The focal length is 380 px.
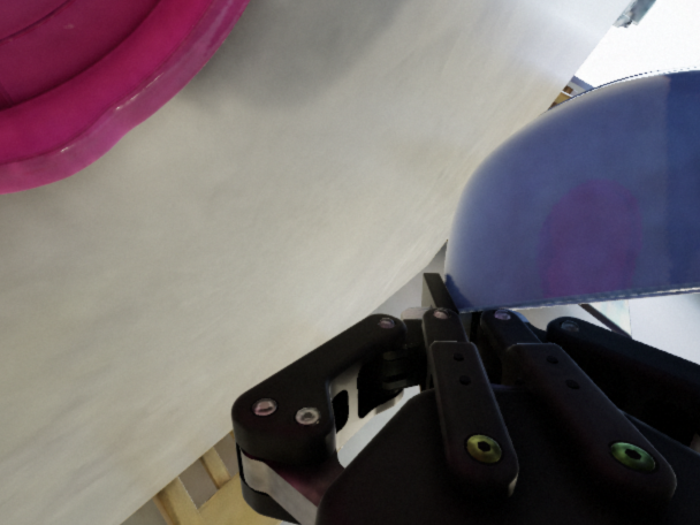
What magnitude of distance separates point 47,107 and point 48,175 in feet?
0.054

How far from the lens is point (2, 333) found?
131 millimetres

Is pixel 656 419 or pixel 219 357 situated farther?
pixel 219 357

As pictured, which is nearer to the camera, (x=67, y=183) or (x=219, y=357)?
(x=67, y=183)

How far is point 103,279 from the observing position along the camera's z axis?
0.150 metres

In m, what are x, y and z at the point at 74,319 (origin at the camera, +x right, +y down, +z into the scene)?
(-0.111, 0.023, 0.153)

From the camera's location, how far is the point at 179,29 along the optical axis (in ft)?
0.307

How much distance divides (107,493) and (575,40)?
0.776 meters

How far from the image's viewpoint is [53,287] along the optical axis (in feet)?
0.439

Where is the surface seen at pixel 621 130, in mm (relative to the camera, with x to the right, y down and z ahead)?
(73, -35, 102)

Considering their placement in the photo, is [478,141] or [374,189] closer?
[374,189]

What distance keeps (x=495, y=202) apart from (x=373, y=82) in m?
0.117

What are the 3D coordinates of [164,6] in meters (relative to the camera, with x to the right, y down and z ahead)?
(-0.047, -0.065, 0.095)

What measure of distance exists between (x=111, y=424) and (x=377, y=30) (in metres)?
0.274

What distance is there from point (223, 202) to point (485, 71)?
0.914ft

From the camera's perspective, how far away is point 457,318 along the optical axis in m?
0.119

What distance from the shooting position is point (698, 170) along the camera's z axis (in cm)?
8.9

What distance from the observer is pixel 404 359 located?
116 mm

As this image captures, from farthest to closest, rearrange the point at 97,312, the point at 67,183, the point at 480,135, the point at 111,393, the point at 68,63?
the point at 480,135, the point at 111,393, the point at 97,312, the point at 67,183, the point at 68,63

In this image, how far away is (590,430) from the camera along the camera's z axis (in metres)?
0.071

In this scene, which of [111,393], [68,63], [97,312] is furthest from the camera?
[111,393]

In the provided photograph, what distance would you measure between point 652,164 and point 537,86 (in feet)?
1.852

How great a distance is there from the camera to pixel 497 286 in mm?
117
